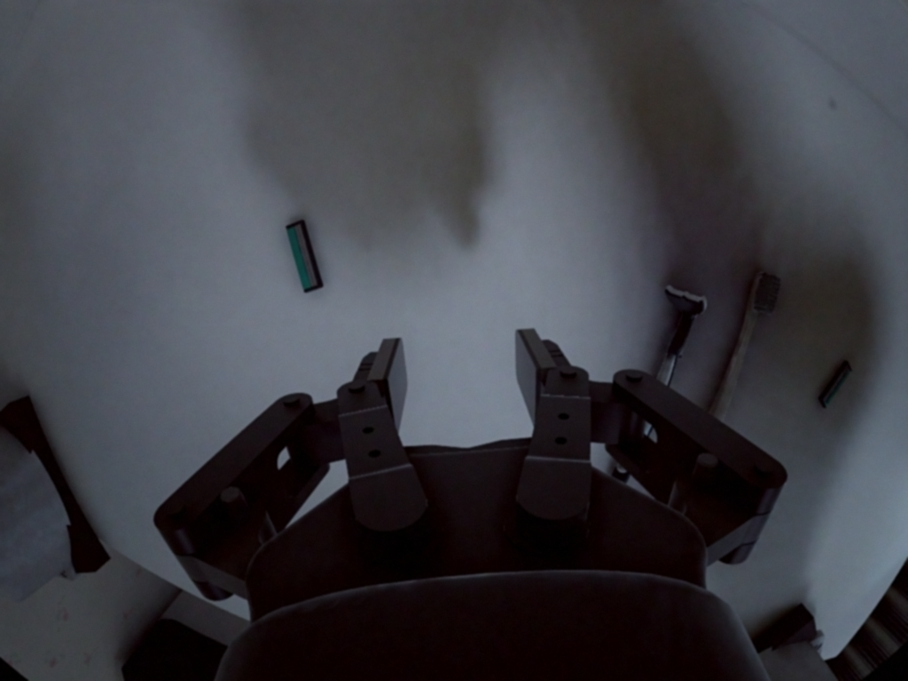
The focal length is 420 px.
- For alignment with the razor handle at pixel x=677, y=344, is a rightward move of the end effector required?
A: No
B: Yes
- B: Yes
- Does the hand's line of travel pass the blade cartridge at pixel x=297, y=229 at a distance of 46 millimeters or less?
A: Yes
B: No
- B: No
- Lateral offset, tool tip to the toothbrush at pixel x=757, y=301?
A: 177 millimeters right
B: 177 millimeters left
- A: 177 millimeters right
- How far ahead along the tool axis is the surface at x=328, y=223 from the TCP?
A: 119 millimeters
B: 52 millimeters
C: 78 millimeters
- C: 78 millimeters
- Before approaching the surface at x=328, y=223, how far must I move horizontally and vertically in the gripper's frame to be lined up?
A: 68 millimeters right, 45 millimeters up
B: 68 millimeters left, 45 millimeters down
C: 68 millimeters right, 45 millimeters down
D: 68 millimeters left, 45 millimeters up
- D: 68 millimeters left, 45 millimeters up
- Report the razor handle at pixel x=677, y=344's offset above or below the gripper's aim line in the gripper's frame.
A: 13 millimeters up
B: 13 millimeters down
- B: 13 millimeters down
